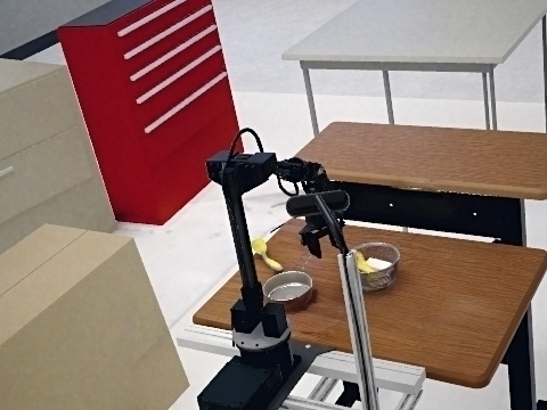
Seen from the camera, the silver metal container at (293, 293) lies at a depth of 1.69 m.
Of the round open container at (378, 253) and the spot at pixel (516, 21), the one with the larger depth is the spot at pixel (516, 21).
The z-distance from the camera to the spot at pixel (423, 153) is 1.84 m.
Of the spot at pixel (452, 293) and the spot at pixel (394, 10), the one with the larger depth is the spot at pixel (394, 10).
